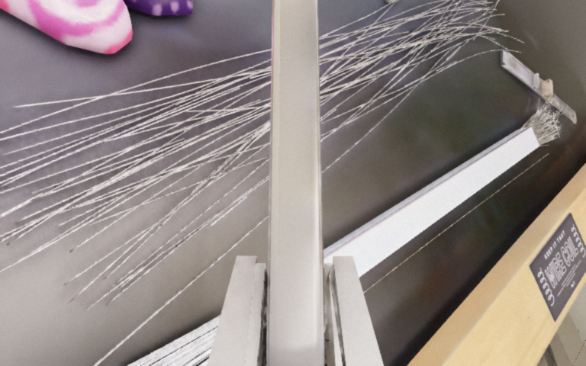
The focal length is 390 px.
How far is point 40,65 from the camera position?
8.00 inches

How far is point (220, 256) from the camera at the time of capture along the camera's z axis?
0.23 meters

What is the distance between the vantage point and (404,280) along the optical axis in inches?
12.13

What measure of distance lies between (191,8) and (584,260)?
0.40m

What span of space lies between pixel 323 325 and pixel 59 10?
0.20 metres

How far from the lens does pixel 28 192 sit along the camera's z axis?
0.19 metres

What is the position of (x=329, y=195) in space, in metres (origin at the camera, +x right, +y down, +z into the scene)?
(0.026, 0.009, 0.286)

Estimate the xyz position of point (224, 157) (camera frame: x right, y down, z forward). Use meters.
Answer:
(-0.042, -0.016, 0.244)

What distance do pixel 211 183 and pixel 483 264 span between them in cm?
27.1

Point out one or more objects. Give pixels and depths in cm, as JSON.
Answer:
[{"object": "flat metal strip", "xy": [518, 69], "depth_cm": 47.5}, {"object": "long white bar", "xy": [419, 204], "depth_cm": 31.0}]

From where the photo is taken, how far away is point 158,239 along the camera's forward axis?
0.711 feet

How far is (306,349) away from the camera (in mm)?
63

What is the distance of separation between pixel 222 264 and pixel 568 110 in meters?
0.53

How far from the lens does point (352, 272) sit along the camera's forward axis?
8.3cm

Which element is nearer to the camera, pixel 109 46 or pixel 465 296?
pixel 109 46

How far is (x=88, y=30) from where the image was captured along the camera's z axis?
19.9 centimetres

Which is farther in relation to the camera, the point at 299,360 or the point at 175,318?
the point at 175,318
